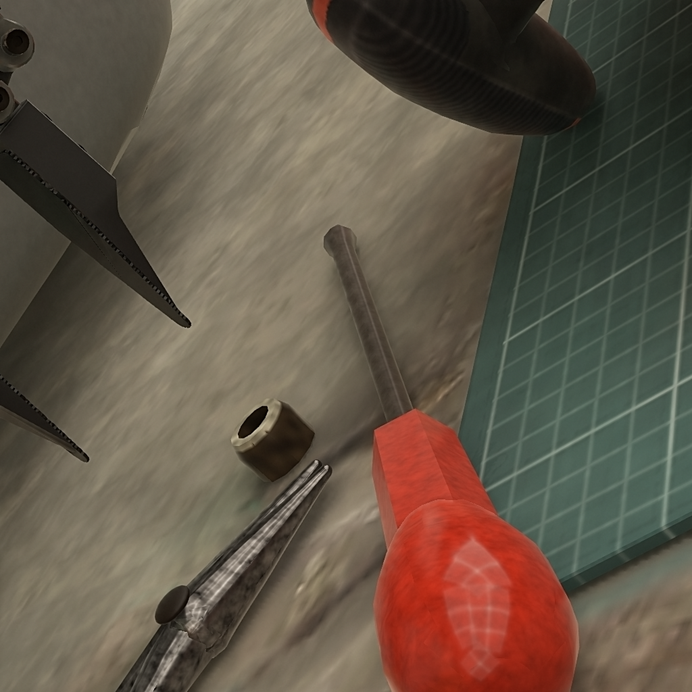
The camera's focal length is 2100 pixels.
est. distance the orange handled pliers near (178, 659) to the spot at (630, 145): 0.163 m
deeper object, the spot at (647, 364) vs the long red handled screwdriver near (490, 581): the spot at (647, 364)
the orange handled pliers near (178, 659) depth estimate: 0.478 m
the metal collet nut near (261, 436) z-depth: 0.528 m
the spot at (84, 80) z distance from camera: 0.699 m
